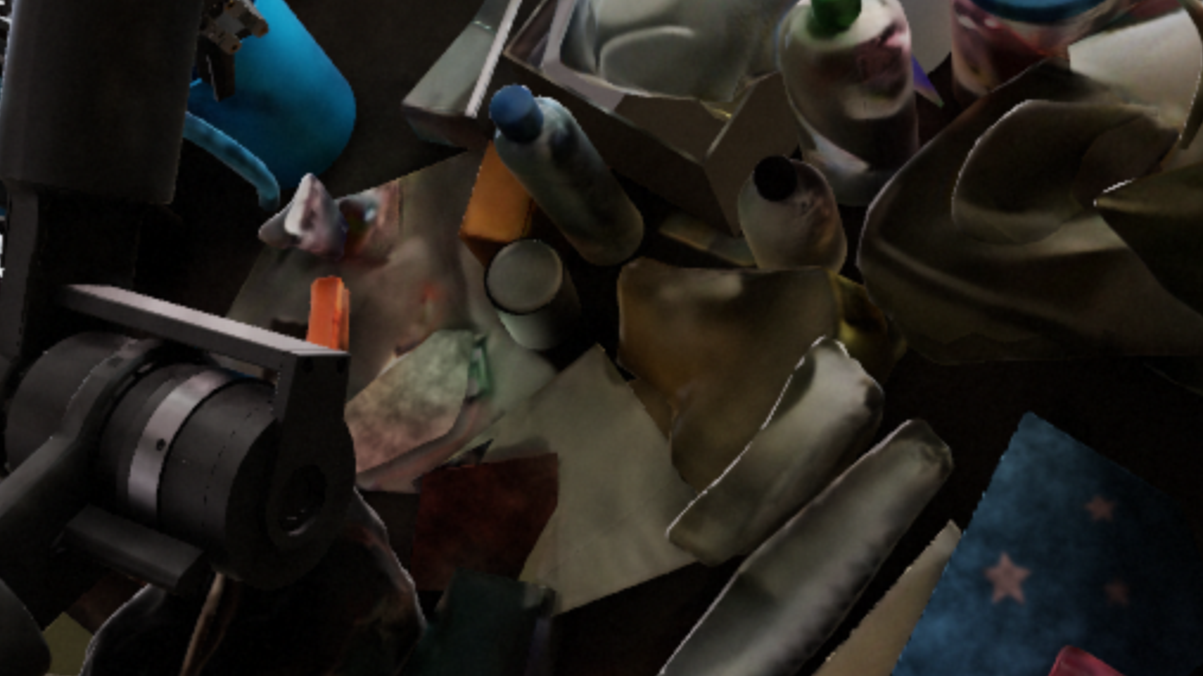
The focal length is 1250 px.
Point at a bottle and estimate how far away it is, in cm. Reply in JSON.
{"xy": [777, 236], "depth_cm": 77.0}
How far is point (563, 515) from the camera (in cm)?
82.0
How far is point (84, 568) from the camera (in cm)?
43.1
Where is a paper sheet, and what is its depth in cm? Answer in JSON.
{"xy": [632, 461], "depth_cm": 81.1}
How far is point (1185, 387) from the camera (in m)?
0.748
